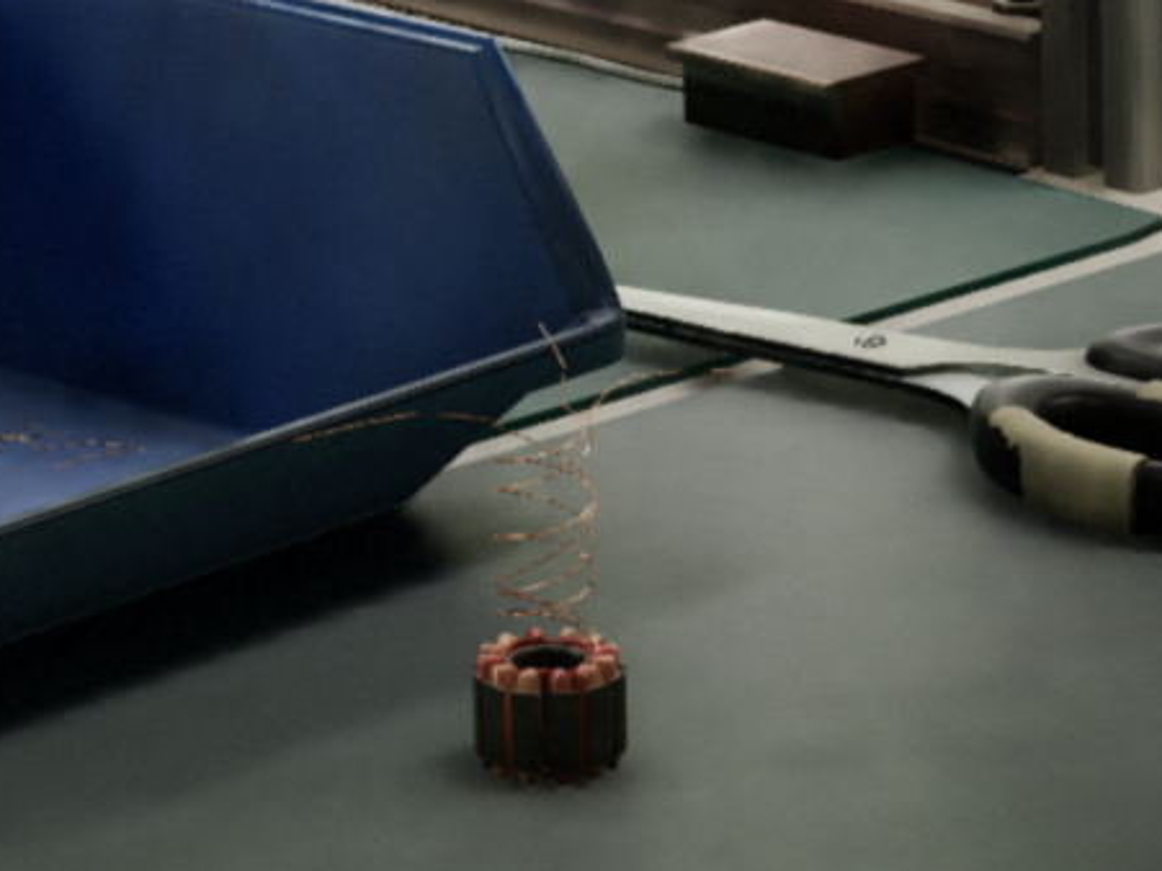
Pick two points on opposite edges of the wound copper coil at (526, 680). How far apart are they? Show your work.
Real size ≈ 1.7 cm
Edges: (471, 683), (625, 677)
Size in the image = √((625 - 471)² + (683 - 677)²) = 154 px
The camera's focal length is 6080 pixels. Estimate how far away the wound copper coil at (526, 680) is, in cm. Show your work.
Distance = focal length · real size / size in the image = 6080 · 1.7 / 154 = 67.1 cm
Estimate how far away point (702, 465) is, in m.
0.799
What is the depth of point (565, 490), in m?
0.793
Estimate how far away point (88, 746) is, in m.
0.715
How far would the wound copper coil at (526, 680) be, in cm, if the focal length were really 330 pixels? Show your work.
Distance = focal length · real size / size in the image = 330 · 1.7 / 154 = 3.6 cm
